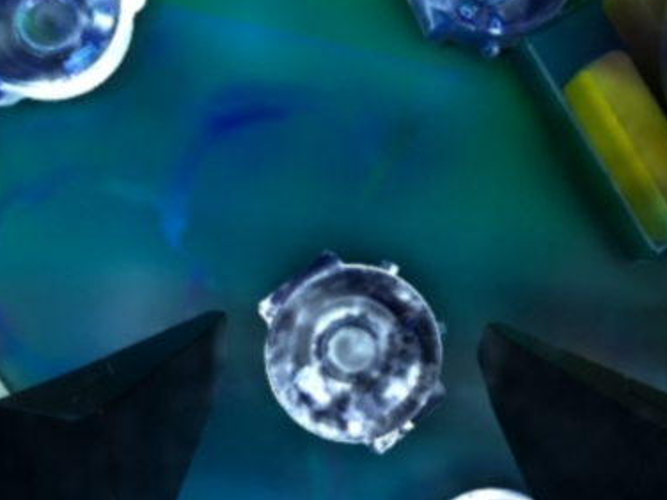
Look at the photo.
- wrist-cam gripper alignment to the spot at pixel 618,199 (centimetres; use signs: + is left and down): -7, -3
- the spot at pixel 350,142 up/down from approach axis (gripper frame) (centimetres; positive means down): -4
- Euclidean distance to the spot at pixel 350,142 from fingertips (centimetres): 6
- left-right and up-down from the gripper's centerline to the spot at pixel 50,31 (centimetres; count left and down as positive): 8, -7
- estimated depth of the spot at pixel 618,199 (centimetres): 12
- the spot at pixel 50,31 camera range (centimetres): 12
